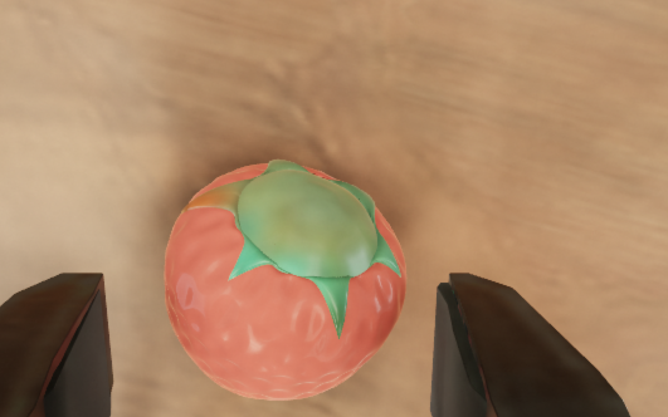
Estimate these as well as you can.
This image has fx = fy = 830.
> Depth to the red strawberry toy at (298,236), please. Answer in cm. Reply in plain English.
Looking through the camera, the red strawberry toy at (298,236) is about 12.2 centimeters away.
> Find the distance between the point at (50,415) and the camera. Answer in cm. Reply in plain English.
The point at (50,415) lies at roughly 10.0 centimeters from the camera.
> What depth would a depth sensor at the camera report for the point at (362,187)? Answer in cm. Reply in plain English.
From where the picture was taken, the point at (362,187) is about 15.4 centimeters away.
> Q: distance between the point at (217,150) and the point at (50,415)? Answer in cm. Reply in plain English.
The straight-line distance between the point at (217,150) and the point at (50,415) is 6.3 centimeters.
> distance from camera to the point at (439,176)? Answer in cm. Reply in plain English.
Looking through the camera, the point at (439,176) is about 15.4 centimeters away.
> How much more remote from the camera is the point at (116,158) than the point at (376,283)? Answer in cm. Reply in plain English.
The distance from the camera to the point at (116,158) minus the distance to the point at (376,283) comes out to 2.3 centimeters.
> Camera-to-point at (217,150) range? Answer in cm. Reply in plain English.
From the lens, the point at (217,150) is about 15.1 centimeters away.
